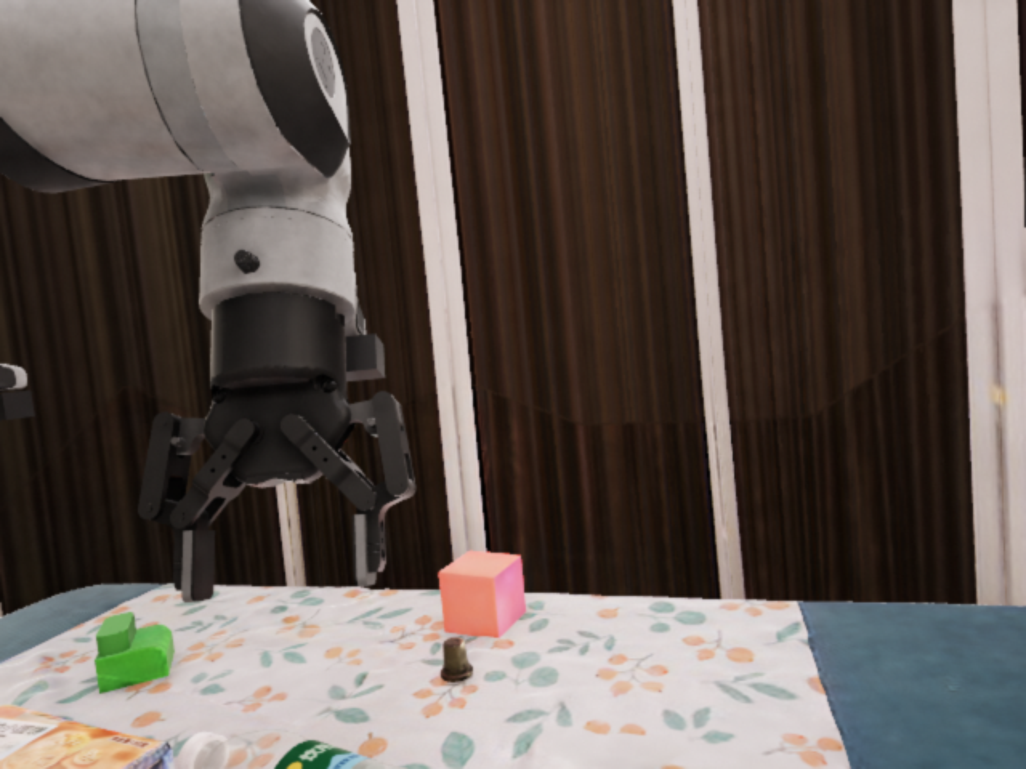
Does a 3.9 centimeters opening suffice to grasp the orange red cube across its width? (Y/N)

N

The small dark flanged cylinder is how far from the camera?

Approximately 61.1 centimeters.

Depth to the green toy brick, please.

67.2 centimeters or so.

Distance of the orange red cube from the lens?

70.0 centimeters.

